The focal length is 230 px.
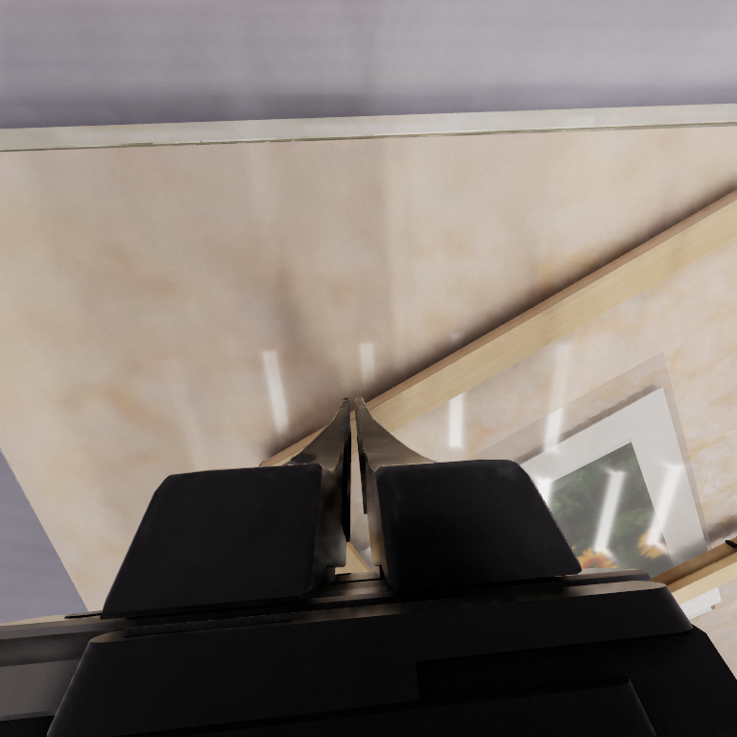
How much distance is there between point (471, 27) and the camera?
0.126 metres

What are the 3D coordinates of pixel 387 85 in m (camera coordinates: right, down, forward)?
(0.013, -0.189, 0.156)

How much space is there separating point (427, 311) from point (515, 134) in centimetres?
11.8

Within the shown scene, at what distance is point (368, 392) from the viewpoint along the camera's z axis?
181 millimetres

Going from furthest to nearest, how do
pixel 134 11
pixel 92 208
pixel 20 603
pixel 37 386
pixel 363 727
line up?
pixel 20 603
pixel 37 386
pixel 92 208
pixel 134 11
pixel 363 727

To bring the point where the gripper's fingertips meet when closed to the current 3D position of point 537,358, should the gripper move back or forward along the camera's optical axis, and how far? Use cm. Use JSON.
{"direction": "forward", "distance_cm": 4.4}

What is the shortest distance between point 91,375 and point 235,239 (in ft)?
0.467

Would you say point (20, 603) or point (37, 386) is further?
point (20, 603)

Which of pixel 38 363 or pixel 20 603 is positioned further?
pixel 20 603

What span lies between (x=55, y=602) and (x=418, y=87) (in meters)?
0.579

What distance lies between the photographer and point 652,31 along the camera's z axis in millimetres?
133

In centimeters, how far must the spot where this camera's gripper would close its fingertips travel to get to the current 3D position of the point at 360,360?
4.0

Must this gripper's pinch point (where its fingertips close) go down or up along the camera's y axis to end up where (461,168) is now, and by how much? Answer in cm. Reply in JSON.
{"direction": "up", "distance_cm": 14.1}

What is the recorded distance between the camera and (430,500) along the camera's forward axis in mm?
31

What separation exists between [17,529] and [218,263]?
13.28 inches

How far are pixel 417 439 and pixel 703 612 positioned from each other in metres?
0.423

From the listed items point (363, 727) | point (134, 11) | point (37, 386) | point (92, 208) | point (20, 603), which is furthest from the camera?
point (20, 603)

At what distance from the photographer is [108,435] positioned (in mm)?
177

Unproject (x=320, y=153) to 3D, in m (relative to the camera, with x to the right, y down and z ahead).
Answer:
(-0.029, -0.131, 0.141)

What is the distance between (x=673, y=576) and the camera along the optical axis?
0.777ft

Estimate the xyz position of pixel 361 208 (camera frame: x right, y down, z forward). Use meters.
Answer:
(-0.005, -0.103, 0.150)

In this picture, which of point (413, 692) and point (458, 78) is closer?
point (413, 692)

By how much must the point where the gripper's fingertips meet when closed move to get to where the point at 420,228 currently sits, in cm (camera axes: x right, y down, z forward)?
(4.3, -10.7, 1.5)

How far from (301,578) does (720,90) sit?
39.2cm

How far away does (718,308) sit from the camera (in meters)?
0.183

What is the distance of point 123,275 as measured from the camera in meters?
0.151

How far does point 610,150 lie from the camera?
15.1cm
